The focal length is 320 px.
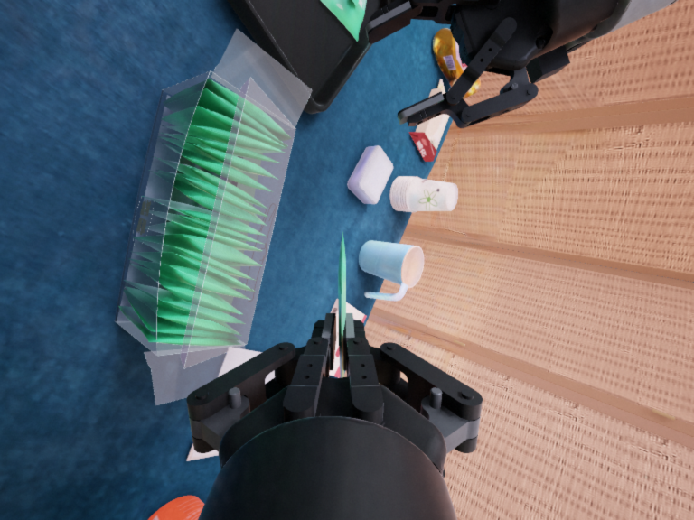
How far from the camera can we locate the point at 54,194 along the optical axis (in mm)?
276

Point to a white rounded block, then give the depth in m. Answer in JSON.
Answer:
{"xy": [373, 168], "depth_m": 0.552}

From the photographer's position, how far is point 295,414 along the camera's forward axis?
0.12 m

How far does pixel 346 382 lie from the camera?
147 mm

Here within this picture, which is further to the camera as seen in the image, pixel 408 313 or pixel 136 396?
pixel 408 313

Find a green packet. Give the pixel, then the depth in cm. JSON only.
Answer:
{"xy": [342, 269], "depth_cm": 21.1}

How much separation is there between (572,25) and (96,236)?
43.5 cm

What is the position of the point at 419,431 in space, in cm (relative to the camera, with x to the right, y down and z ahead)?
(2.7, 6.4, 12.0)

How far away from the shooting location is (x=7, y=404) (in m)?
0.28

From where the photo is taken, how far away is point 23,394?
28.4 cm

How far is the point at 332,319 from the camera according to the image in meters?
0.21

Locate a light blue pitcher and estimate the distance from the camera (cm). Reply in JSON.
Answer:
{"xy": [408, 271], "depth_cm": 61.9}

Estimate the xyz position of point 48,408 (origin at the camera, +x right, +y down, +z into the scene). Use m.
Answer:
(-0.278, 0.139, 0.299)

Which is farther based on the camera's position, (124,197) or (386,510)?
(124,197)

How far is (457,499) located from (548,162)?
0.98 metres

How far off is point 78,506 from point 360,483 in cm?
43.4

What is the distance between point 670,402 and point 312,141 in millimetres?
1042

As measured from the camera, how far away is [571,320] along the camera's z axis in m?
1.00

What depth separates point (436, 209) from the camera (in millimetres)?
626

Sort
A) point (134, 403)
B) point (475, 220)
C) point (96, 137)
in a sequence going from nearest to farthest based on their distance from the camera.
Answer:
point (96, 137) → point (134, 403) → point (475, 220)
